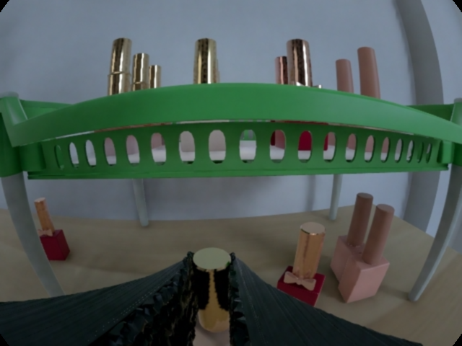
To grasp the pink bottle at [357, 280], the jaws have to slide right.
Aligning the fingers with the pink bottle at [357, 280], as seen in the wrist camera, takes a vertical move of four centimetres down.
